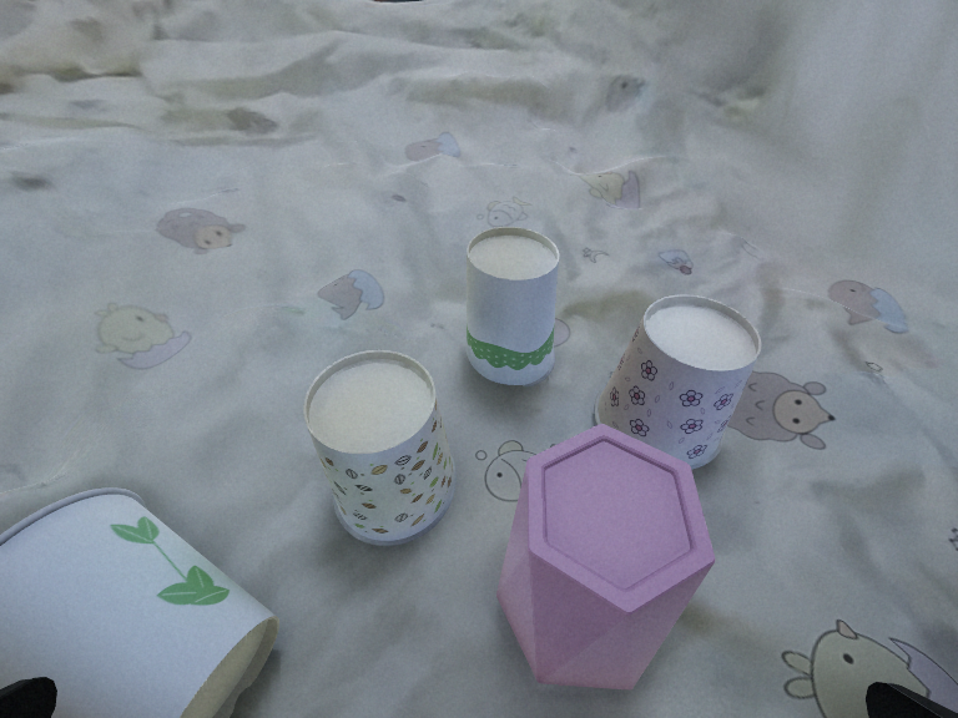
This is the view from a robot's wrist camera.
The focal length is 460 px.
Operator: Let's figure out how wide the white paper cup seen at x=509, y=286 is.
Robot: 50 mm
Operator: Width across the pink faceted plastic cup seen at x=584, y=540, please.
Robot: 58 mm
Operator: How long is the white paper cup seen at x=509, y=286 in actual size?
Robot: 94 mm
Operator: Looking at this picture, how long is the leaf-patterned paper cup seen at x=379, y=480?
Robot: 93 mm
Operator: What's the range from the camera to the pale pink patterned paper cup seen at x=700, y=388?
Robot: 206 mm
